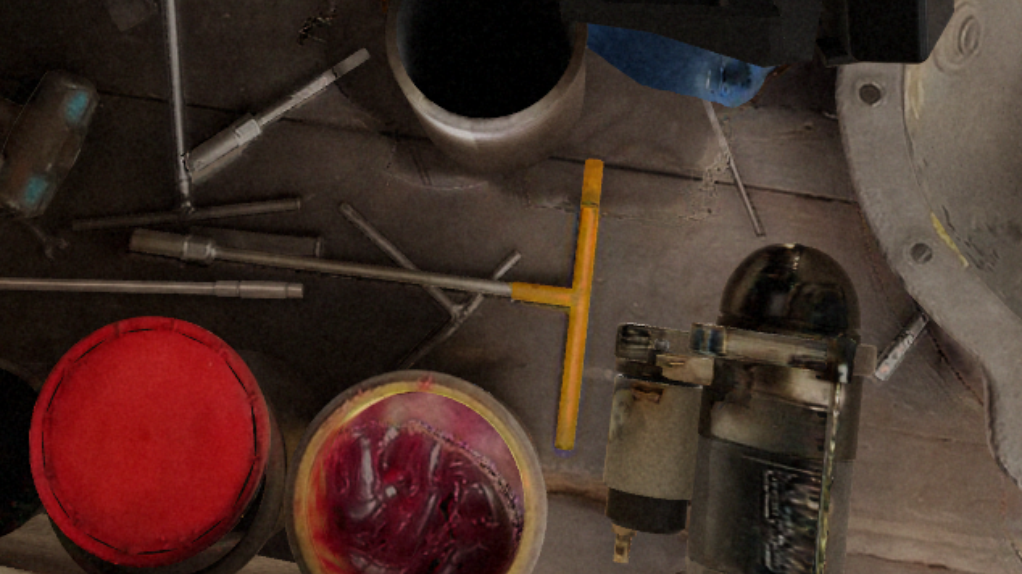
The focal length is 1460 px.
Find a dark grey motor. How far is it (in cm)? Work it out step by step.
Position in the image: (737, 442)
Endpoints: (607, 432), (854, 467)
Size in the image = √((854 − 607)² + (467 − 432)²) = 249 px
Real size ≈ 11.9 cm
Distance = focal length × real size / size in the image = 1460 × 11.9 / 249 = 69.8 cm
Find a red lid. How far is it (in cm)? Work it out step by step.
Position in the image: (108, 439)
Endpoints: (149, 316), (149, 567)
Size in the image = 567 − 316 = 251 px
Real size ≈ 10.5 cm
Distance = focal length × real size / size in the image = 1460 × 10.5 / 251 = 61.1 cm
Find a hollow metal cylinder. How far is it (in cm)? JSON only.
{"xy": [490, 74], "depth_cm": 81.0}
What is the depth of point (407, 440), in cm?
67.0
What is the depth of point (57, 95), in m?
0.814
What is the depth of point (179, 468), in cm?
62.7
